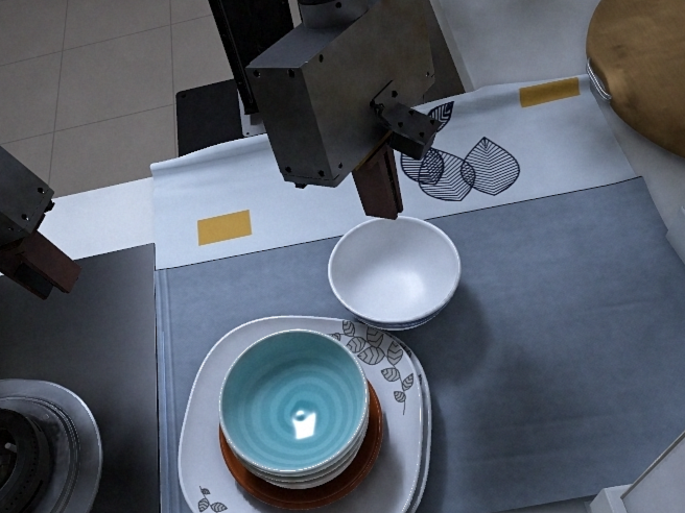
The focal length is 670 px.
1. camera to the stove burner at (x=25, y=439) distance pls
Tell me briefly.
Approximately 58.0 cm.
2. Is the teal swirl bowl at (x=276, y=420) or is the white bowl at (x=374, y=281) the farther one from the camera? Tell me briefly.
The white bowl is farther.
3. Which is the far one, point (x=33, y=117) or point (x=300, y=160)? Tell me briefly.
That's point (x=33, y=117).
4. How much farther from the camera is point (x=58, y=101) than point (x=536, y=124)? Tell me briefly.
Something like 139.5 cm.
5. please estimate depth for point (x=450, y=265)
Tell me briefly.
62.9 cm.
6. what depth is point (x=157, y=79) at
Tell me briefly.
About 215.0 cm from the camera.
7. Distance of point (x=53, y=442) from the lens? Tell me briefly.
I'd estimate 61.1 cm.
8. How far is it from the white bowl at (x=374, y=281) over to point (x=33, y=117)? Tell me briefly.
I get 186.5 cm.
